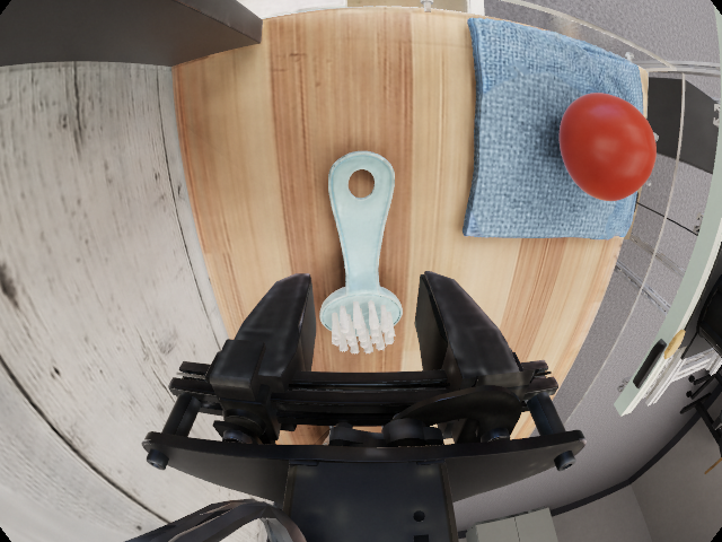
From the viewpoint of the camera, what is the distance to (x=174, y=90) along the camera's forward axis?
0.357 ft

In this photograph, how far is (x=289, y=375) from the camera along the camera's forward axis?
0.067m

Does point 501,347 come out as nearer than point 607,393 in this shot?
Yes

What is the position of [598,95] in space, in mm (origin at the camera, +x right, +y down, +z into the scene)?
(92, -68, 79)

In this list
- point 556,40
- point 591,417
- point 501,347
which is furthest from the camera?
point 591,417

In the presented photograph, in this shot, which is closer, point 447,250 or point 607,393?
point 447,250

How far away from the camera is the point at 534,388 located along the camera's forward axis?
0.063m

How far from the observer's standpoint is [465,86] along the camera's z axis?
0.358 feet

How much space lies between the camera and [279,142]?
124mm

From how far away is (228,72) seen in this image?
0.351ft

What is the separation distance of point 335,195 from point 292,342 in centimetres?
7.8

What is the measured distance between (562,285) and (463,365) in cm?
13.8

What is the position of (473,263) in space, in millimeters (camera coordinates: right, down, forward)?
(58, -4, 151)

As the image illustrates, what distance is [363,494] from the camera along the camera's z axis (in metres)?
0.040

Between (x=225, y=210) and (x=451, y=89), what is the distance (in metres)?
0.120

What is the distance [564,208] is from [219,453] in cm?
16.5

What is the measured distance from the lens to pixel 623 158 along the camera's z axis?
0.245 feet

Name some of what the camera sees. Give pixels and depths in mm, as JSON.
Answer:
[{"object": "light blue brush", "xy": [375, 304], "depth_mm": 143}]
